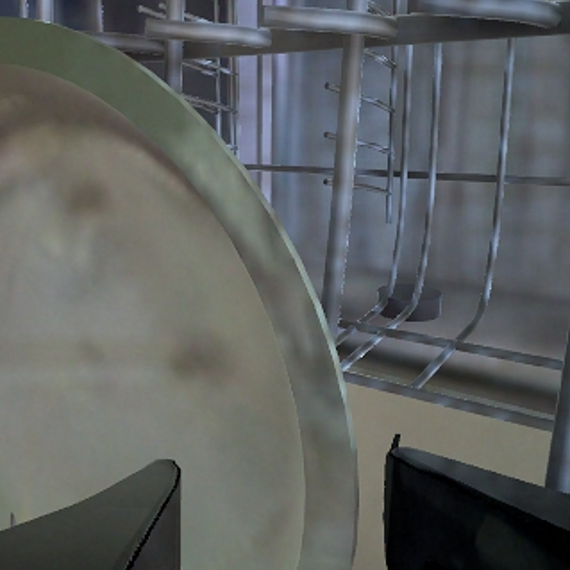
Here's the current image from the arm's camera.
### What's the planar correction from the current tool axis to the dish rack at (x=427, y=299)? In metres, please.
It's 0.110 metres right and 0.052 metres down in the gripper's frame.

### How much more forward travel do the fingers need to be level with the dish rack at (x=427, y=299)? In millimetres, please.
The dish rack at (x=427, y=299) is 285 millimetres ahead.

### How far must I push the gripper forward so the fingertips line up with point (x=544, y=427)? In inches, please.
Close to 6.0 inches.

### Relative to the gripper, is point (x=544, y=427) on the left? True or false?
false

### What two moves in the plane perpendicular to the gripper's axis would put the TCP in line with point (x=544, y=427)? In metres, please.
The in-plane displacement from the gripper axis to point (x=544, y=427) amounts to 0.115 metres right and 0.065 metres down.

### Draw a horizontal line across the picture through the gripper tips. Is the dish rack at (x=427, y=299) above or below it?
In the picture, the dish rack at (x=427, y=299) is above the gripper tips.

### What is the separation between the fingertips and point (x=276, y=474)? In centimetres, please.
approx 0.9 centimetres

